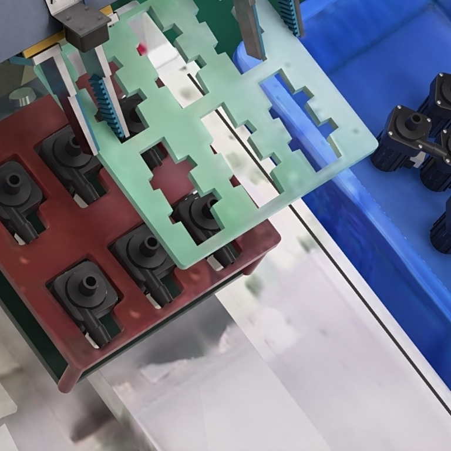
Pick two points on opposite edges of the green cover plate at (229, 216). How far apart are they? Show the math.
Real size ≈ 19.7 cm
Edge pixels: (145, 1), (276, 212)
Size in pixels = √((276 - 145)² + (212 - 1)²) = 248 px
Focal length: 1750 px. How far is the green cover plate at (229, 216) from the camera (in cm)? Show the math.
Depth = focal length · real size / size in pixels = 1750 · 19.7 / 248 = 139.0 cm
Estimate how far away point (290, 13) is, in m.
1.35
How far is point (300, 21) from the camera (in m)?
1.36
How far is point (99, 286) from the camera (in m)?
1.30
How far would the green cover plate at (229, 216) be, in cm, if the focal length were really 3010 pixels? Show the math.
Depth = focal length · real size / size in pixels = 3010 · 19.7 / 248 = 239.1 cm
